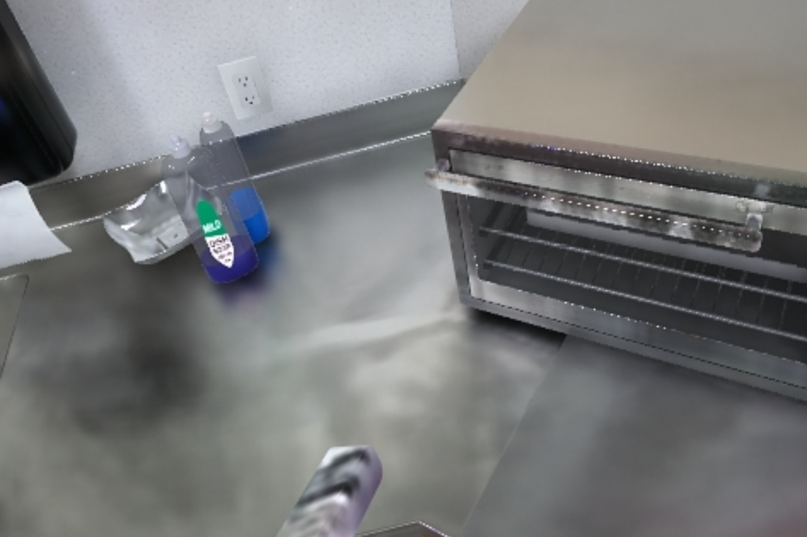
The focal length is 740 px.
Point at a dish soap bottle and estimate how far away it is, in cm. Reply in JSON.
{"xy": [234, 253], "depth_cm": 118.1}
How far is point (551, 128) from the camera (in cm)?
81.2
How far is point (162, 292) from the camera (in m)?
1.23
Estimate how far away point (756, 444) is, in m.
0.83
